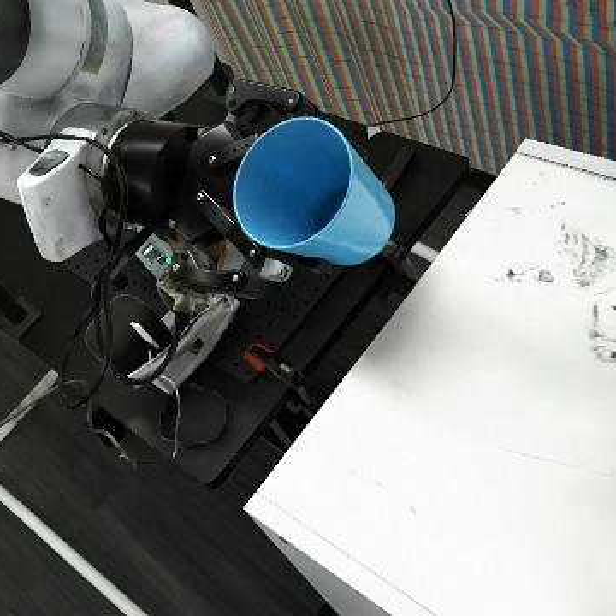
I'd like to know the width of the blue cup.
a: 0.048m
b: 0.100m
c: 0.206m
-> b
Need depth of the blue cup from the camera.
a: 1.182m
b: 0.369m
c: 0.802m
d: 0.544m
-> d
